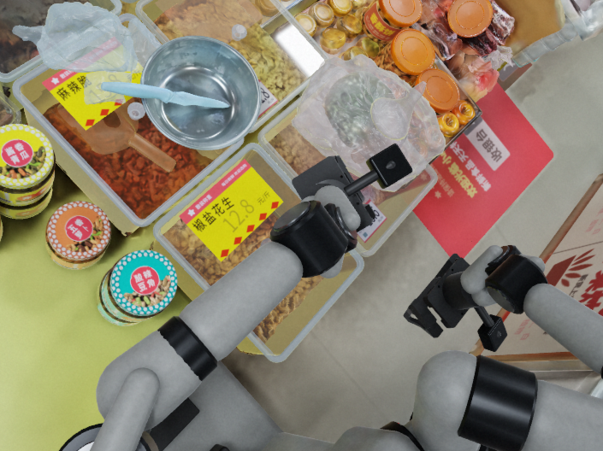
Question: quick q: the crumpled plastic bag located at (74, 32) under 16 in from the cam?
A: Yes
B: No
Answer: B

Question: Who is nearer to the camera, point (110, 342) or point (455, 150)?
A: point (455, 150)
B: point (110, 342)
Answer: B

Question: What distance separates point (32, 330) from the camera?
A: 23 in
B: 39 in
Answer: B

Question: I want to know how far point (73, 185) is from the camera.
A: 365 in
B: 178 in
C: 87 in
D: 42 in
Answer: D

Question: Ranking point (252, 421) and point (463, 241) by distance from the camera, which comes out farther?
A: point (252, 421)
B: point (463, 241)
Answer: B

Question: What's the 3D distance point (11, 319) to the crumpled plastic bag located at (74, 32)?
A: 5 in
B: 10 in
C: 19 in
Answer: C

